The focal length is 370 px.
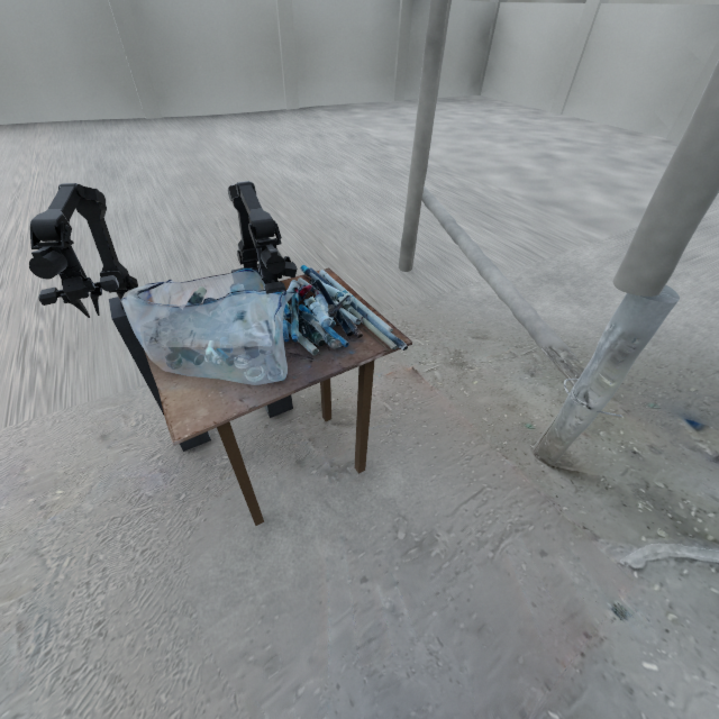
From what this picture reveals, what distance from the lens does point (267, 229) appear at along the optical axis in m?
1.057

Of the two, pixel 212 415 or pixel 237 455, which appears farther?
pixel 237 455

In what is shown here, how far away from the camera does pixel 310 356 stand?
1.179m

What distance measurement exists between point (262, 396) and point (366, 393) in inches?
18.48

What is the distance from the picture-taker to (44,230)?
92.6 centimetres

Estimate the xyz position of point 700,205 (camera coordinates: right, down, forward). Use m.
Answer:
(0.908, -0.411, 0.975)

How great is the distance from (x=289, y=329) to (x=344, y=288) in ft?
1.086

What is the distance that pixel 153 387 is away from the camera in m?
1.546

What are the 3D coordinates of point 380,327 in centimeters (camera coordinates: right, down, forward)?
(7.2, -11.1, 127.2)

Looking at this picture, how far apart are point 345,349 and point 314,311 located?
0.606 feet

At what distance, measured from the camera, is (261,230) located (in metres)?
1.050

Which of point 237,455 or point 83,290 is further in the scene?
point 237,455

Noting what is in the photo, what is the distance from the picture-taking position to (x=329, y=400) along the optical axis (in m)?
1.935

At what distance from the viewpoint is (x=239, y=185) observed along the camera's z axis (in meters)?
1.125

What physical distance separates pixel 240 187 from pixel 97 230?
19.33 inches

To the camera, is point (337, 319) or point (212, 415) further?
point (337, 319)

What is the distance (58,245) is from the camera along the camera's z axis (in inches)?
36.86
